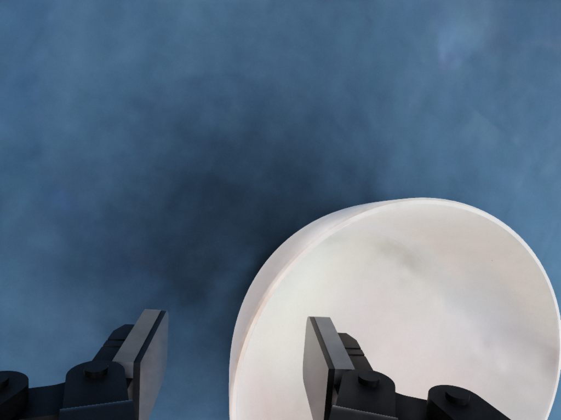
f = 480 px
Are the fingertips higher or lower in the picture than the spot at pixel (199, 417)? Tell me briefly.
The fingertips are higher in the picture.
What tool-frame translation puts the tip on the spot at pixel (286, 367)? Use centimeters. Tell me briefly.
1.9 cm right, 2.6 cm down and 3.7 cm forward in the gripper frame.
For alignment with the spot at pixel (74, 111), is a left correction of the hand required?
Yes.
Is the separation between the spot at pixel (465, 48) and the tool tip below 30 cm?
Yes.
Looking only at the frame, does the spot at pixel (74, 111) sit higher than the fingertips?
Yes.
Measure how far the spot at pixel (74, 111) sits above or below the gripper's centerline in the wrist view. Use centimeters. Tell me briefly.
Looks like 7.3 cm up.
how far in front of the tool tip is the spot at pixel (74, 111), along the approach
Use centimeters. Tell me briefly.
The spot at pixel (74, 111) is 2.8 cm ahead.
